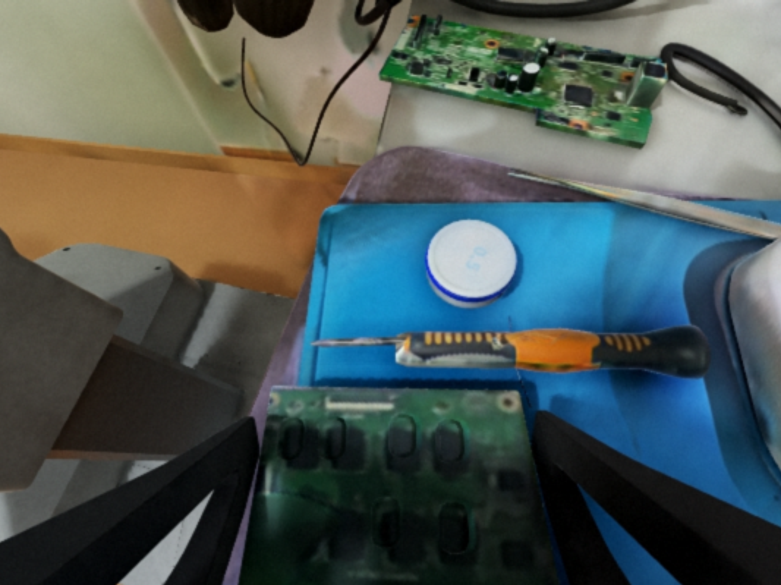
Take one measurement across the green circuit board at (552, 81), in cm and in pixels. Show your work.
True size ≈ 13.8 cm
Endpoints: (394, 46), (652, 104)
Apparent size = √((652 − 394)² + (104 − 46)²) = 264 px
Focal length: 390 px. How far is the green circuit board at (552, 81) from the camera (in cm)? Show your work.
Distance = focal length × true size ÷ apparent size = 390 × 13.8 ÷ 264 = 20.4 cm
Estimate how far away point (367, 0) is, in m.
0.700
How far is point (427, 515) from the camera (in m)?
0.104
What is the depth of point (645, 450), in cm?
12.8
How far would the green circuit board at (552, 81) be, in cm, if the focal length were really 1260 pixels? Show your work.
Distance = focal length × true size ÷ apparent size = 1260 × 13.8 ÷ 264 = 65.9 cm
